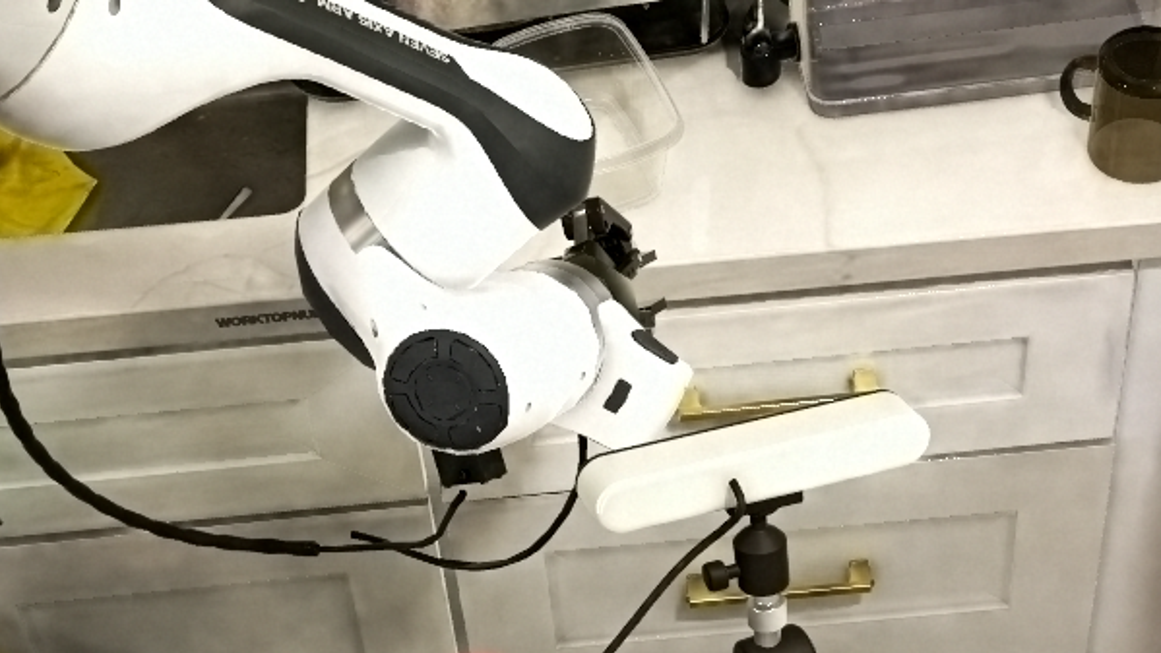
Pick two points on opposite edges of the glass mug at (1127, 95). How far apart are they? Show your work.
Physical size ≈ 10.7 cm
Opposite edges: (1117, 179), (1136, 27)
Apparent size = sqrt((1136 - 1117)^2 + (179 - 27)^2) = 153 px
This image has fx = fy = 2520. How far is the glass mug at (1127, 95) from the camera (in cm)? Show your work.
Depth = focal length * physical size / apparent size = 2520 * 10.7 / 153 = 176.2 cm
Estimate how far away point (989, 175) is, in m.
1.799
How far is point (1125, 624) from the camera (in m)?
2.158
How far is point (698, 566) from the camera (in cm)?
203.8
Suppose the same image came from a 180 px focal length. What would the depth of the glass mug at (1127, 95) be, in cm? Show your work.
Depth = focal length * physical size / apparent size = 180 * 10.7 / 153 = 12.6 cm
